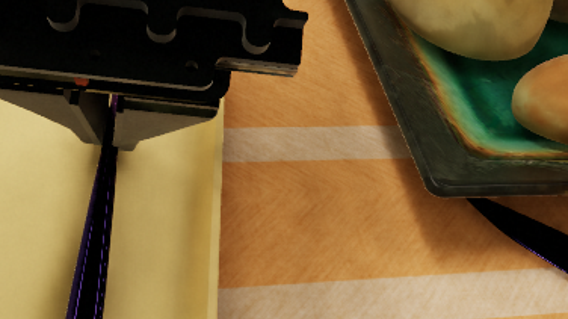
Input: Depth estimate for the surface at 392,59, please.
Output: I'd estimate 29.1 centimetres.
Input: Along the viewing direction, how far away is the surface at 330,103?
Output: The camera is 30.4 centimetres from the surface at 330,103.
Input: What is the true 3D distance from the surface at 392,59 to the surface at 257,144?
Output: Around 5.7 centimetres.
Input: the surface at 61,62 or the surface at 257,144 nearer to camera
Output: The nearer one is the surface at 61,62.
Input: Give me the depth of the surface at 419,15.
Output: Depth: 31.4 centimetres.
Input: Please report the distance between the lens and the surface at 254,120.
Output: The depth is 29.0 centimetres.
Input: Say whether the surface at 289,278 is located less than 10 centimetres from the camera that shot this. Yes or no?
Output: No
Input: Next, the distance between the surface at 419,15 and the surface at 61,62.
Output: The distance is about 18.1 centimetres.
